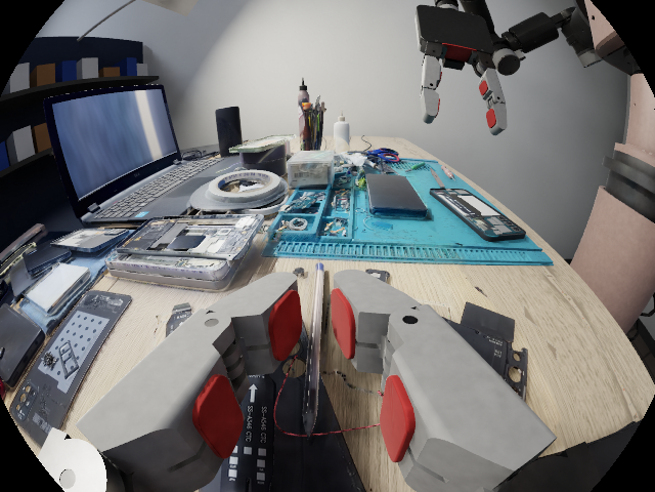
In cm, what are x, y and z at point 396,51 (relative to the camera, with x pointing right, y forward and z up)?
(30.8, 83.7, 86.4)

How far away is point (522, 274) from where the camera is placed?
191mm

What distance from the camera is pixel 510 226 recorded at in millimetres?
255

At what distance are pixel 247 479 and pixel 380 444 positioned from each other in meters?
0.06

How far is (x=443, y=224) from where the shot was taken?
0.899 ft

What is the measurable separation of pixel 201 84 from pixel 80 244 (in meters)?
1.13

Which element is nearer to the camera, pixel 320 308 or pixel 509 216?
pixel 320 308

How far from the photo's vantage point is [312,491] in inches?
2.72

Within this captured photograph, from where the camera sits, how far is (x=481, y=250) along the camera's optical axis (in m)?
0.22

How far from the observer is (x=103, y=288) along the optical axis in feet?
0.59

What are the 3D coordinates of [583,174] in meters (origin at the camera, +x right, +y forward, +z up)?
(1.723, 0.970, 0.478)

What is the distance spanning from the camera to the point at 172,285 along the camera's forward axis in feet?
0.63

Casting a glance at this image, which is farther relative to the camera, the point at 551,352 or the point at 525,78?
the point at 525,78

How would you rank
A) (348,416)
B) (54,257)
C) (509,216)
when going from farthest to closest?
(509,216)
(54,257)
(348,416)

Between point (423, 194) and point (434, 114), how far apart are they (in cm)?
13.0

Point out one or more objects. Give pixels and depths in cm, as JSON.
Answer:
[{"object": "phone chassis", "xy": [246, 224], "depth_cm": 22.9}, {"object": "phone back cover", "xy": [89, 318], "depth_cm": 14.1}, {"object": "clear ballpoint pen", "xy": [310, 393], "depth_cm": 10.7}]

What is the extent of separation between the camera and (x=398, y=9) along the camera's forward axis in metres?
0.72

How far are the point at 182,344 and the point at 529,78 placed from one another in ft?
5.25
